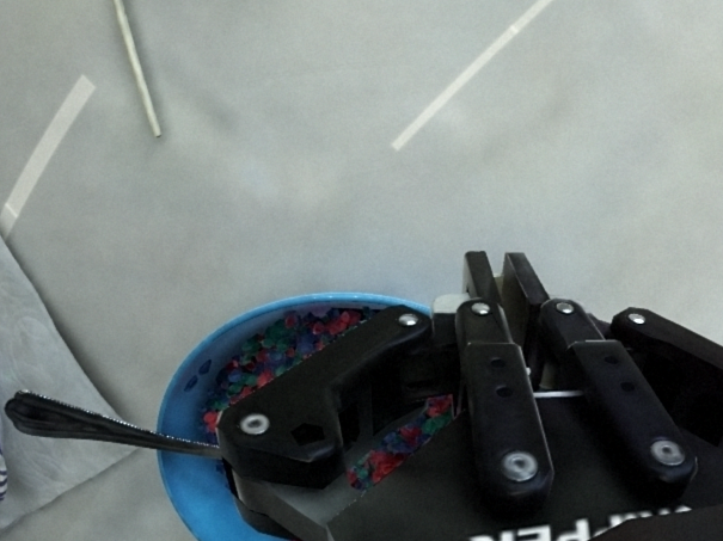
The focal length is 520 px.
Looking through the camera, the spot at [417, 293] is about 253 mm away.
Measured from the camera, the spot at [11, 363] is 281 mm away.
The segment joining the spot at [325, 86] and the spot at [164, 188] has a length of 96 mm.
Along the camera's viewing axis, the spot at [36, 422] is 181 mm out.
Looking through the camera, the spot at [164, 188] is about 248 mm away.
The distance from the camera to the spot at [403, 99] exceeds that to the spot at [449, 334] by 105 mm.
